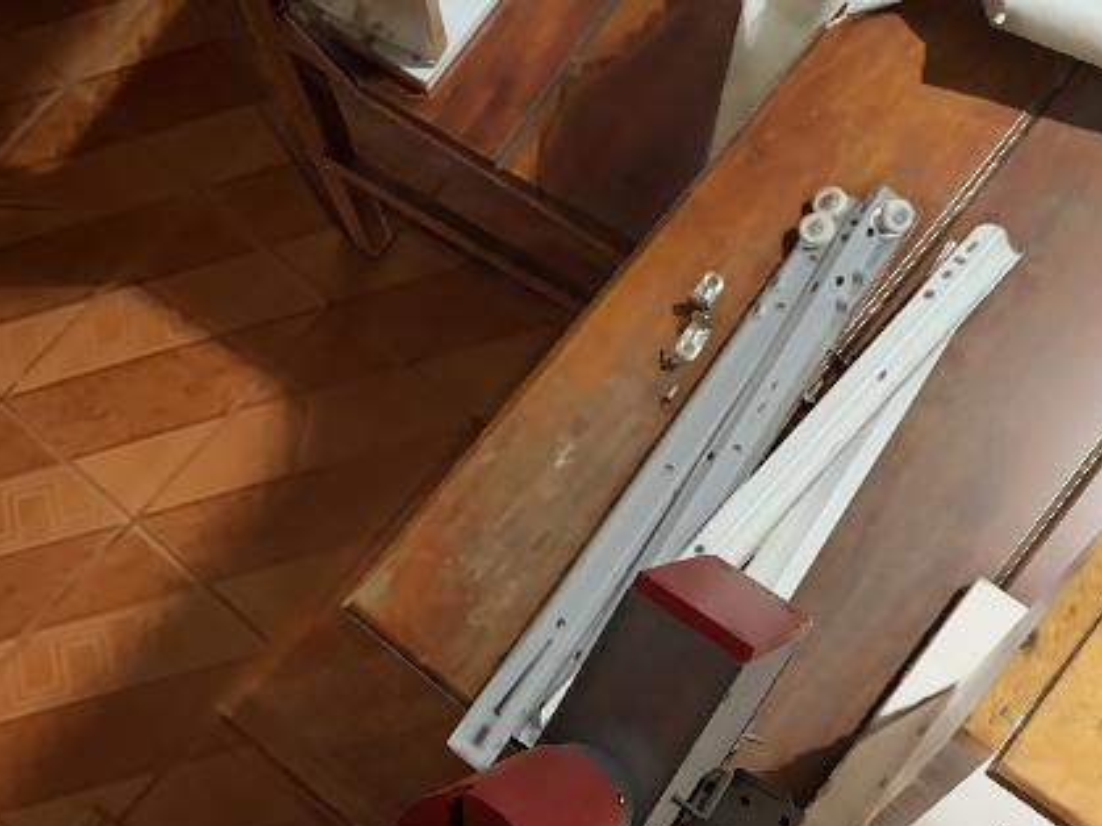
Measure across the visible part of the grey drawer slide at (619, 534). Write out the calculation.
True span ~ 35.8 cm
Opposite edges: (466, 762), (847, 195)
Span in the image = sqrt((847 - 466)**2 + (762 - 195)**2) = 683 px
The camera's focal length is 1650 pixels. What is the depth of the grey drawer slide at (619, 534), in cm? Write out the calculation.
Distance from the camera = focal length * true span / span in the image = 1650 * 35.8 / 683 = 86.5 cm
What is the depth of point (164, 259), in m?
1.79
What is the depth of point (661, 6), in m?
1.27
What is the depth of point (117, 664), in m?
1.68
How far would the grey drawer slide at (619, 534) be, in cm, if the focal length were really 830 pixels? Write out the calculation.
Distance from the camera = focal length * true span / span in the image = 830 * 35.8 / 683 = 43.5 cm
